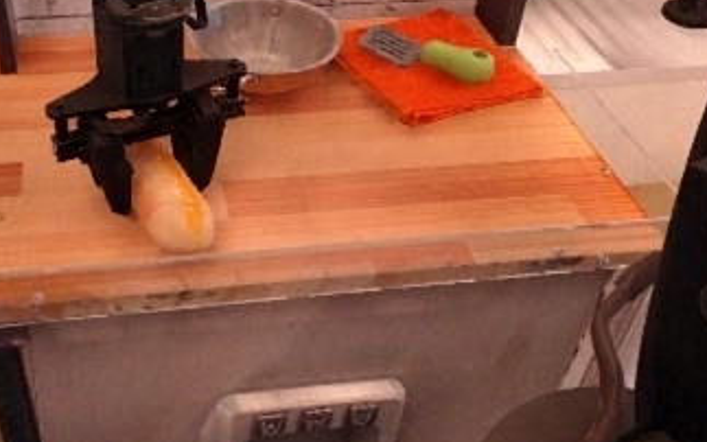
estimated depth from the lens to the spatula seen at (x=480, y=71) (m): 0.536
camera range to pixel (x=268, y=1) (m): 0.557
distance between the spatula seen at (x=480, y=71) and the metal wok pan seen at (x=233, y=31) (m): 0.160
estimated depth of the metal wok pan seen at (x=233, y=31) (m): 0.555
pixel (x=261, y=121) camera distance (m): 0.503
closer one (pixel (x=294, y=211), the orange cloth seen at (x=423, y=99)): pixel (x=294, y=211)
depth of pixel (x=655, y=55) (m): 0.613
